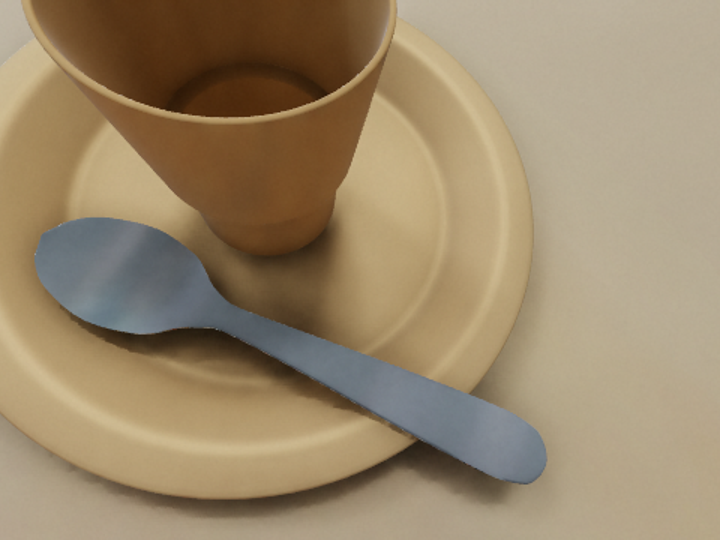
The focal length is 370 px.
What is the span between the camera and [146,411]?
0.089 meters

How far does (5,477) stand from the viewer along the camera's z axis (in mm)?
91

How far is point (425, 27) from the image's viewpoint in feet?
0.530

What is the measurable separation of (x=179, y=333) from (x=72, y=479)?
4.1 cm

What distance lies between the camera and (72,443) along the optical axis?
8.2 cm

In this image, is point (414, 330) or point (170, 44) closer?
point (170, 44)

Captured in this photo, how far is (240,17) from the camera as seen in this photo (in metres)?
0.088

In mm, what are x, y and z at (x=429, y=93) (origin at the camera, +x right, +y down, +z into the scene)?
(26, -64, 133)

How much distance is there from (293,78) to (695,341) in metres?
0.161

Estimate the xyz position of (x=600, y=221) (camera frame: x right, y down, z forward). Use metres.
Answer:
(0.094, -0.019, 0.140)

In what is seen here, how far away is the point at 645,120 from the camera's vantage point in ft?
0.532

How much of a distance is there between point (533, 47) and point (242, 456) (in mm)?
199

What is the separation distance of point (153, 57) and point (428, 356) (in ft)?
0.320

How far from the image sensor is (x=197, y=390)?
0.098 metres

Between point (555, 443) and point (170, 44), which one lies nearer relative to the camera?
point (170, 44)

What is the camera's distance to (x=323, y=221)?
0.362 feet

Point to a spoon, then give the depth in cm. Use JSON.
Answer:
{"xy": [140, 291], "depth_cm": 10.2}

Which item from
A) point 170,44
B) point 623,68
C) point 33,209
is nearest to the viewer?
point 170,44
